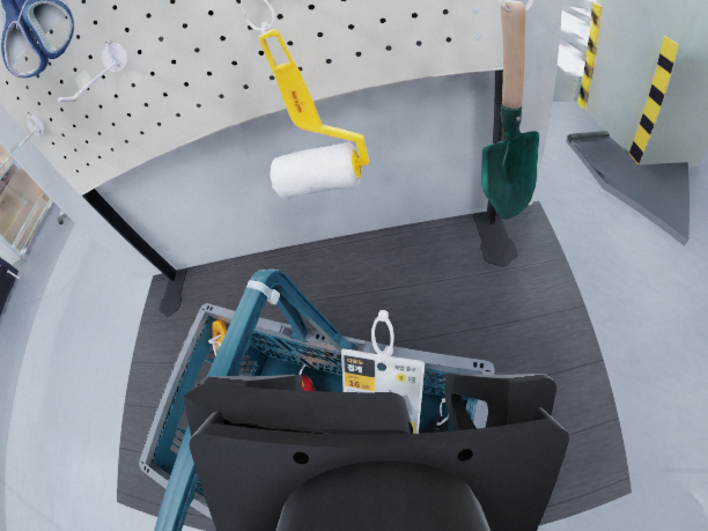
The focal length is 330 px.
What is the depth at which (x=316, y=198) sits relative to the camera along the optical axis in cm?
47.0

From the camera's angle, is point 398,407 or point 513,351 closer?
point 398,407

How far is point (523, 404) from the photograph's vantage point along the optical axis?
0.096 m

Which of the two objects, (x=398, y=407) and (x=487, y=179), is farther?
(x=487, y=179)

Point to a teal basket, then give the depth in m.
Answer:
(262, 345), 0.387 m

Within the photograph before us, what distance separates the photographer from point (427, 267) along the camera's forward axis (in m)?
0.472

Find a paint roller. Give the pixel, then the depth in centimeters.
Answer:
[319,176], 27.8 centimeters

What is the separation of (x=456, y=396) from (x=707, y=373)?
1678 millimetres

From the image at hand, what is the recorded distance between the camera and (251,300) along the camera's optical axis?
18.3 cm

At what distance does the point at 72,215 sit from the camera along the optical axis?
17.58 inches

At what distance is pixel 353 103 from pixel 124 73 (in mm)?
260

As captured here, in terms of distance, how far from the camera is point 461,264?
1.514 feet

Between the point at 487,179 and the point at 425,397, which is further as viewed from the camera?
the point at 425,397

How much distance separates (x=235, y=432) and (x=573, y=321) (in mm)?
440

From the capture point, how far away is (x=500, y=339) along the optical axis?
387mm

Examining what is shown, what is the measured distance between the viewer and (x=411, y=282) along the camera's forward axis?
18.31 inches

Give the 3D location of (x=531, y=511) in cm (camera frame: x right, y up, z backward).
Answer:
(5.3, -7.4, -7.0)

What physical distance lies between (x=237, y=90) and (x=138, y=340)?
49.6 cm

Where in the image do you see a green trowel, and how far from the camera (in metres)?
(508,177), 0.279 metres

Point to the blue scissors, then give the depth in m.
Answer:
(68, 38), 0.148 m

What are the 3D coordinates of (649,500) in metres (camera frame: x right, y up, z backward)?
(1.098, -0.887, -0.650)
